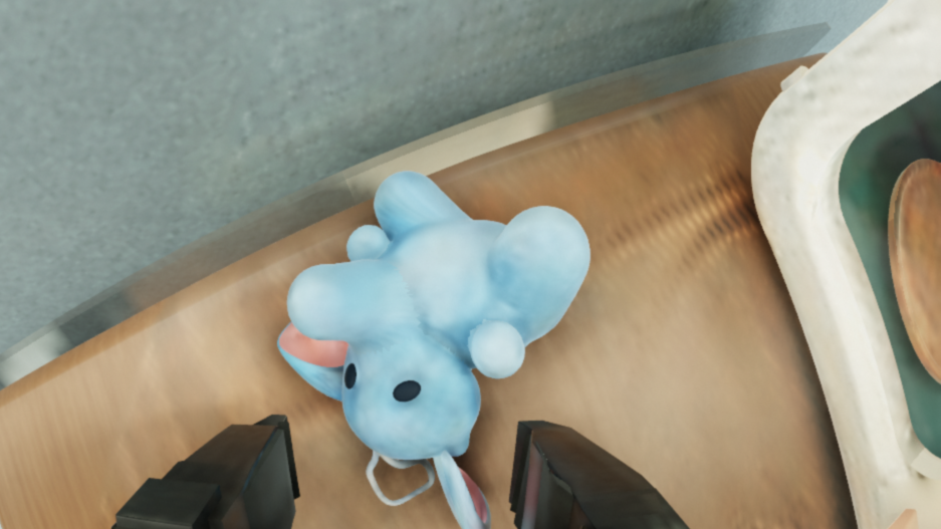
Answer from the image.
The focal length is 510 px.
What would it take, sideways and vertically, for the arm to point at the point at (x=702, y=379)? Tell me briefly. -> 86 millimetres to the right and 4 millimetres up, roughly.
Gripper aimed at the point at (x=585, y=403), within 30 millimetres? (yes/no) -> No.
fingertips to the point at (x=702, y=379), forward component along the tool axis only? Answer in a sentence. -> I'd say 22 millimetres.
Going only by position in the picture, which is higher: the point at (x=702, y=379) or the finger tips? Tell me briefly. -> The point at (x=702, y=379) is higher in the picture.
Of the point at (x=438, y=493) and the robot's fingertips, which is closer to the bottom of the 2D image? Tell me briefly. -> The point at (x=438, y=493) is nearer the bottom of the 2D image than the robot's fingertips.
